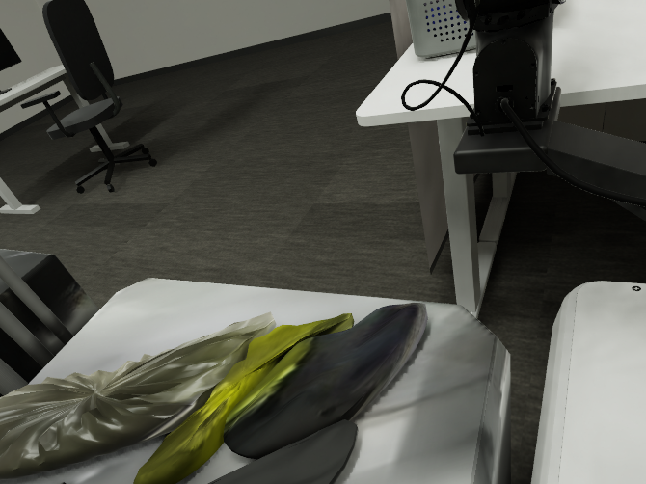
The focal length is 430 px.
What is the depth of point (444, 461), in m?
0.444
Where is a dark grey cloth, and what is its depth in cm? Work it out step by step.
Pixel: (380, 339)
Edges: (225, 423), (420, 340)
Apparent size = √((420 − 225)² + (423 − 340)²) = 212 px
Actual size ≈ 25.9 cm
Distance from the camera = focal length × actual size / apparent size = 430 × 25.9 / 212 = 52.5 cm
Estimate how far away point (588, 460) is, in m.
0.403
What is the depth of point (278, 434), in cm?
47.4
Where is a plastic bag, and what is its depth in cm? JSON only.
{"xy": [145, 393], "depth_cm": 58.5}
